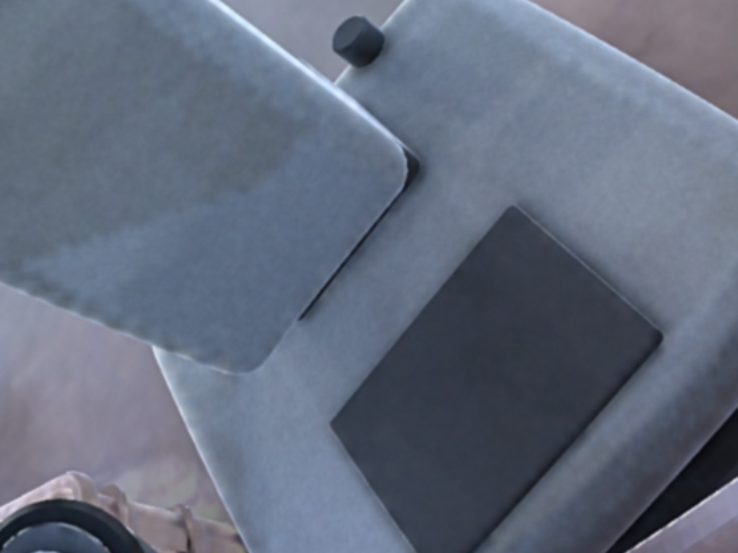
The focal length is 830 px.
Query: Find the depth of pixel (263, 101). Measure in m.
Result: 0.388
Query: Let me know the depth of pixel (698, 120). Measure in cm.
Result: 47.6
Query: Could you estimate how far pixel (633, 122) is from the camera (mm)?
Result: 502
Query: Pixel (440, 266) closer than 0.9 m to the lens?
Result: yes
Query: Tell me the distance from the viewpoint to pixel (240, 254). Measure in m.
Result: 0.431
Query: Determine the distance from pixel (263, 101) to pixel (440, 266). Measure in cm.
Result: 21.7
